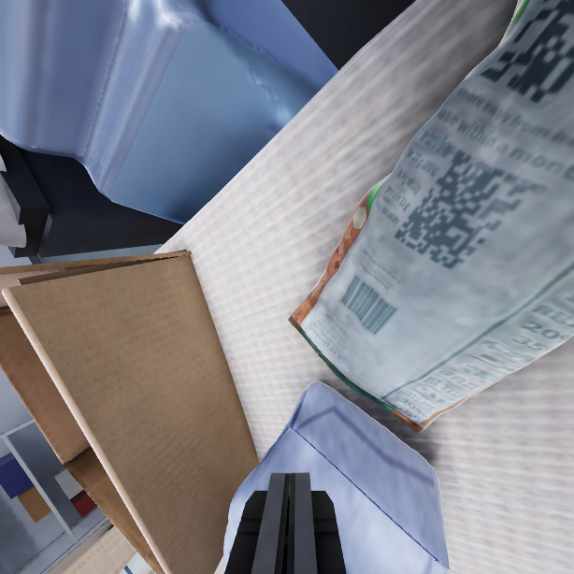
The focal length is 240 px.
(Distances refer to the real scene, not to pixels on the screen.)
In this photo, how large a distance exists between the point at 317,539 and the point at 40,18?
35.9 cm

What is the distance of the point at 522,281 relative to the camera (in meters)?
0.068

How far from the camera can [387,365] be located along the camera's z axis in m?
0.107

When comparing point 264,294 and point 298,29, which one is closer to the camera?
point 264,294

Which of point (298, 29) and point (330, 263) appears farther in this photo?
point (298, 29)

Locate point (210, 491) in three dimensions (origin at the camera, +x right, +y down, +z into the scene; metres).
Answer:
(-0.062, 0.173, 0.179)

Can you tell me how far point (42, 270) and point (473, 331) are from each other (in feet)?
0.675

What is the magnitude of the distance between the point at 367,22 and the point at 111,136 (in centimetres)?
29.2

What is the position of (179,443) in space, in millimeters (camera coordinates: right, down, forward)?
(-78, 118, 165)

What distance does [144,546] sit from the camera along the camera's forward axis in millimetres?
207

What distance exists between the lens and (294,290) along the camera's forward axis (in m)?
0.153

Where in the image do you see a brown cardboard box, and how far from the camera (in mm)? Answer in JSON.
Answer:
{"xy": [178, 430], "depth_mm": 166}

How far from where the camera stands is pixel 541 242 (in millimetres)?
63

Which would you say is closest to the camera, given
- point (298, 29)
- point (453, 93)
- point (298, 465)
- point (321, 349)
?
point (453, 93)

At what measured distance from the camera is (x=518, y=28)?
6.3 centimetres

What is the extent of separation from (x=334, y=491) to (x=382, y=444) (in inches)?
1.74

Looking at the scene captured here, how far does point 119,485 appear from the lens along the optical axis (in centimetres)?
13.2

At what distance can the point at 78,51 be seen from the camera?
9.48 inches
